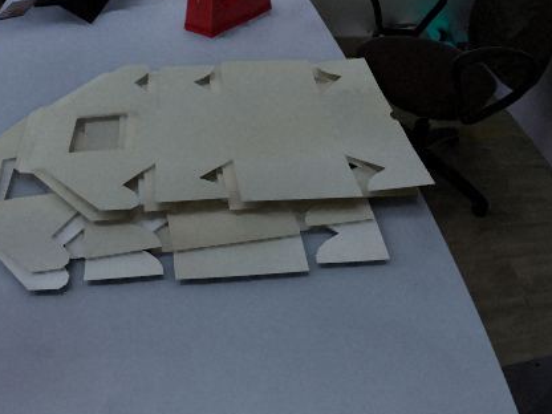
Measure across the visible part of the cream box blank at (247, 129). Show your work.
Real size ≈ 44.2 cm
Edges: (37, 141), (399, 122)
Size in pixels = √((399 − 37)² + (141 − 122)²) = 362 px
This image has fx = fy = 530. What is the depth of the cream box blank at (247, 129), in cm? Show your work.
Depth = focal length × real size / size in pixels = 530 × 44.2 / 362 = 64.7 cm
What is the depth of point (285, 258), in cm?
49.3
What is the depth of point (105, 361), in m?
0.425
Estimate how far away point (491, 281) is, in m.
1.536
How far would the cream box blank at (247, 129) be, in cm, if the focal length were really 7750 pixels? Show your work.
Depth = focal length × real size / size in pixels = 7750 × 44.2 / 362 = 946.3 cm
